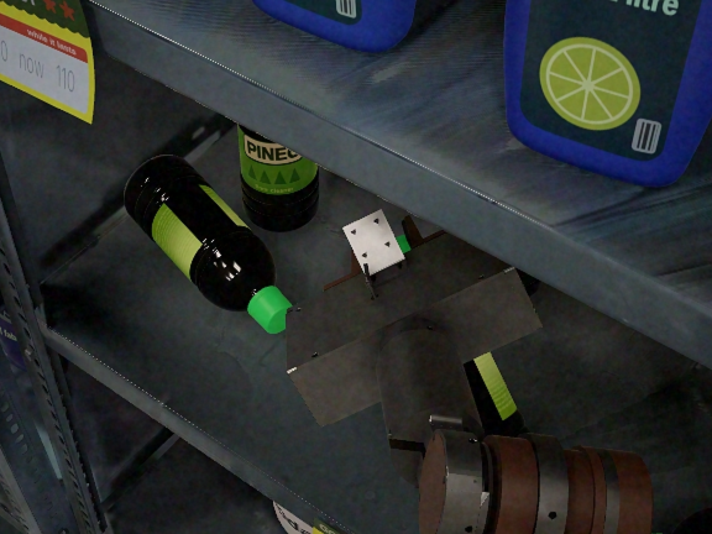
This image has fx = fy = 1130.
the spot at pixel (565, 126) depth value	47.4 centimeters
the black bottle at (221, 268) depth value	88.6 centimeters
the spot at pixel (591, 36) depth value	43.7 centimeters
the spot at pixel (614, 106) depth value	45.4 centimeters
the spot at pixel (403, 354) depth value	60.4 centimeters
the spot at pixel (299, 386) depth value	65.7 centimeters
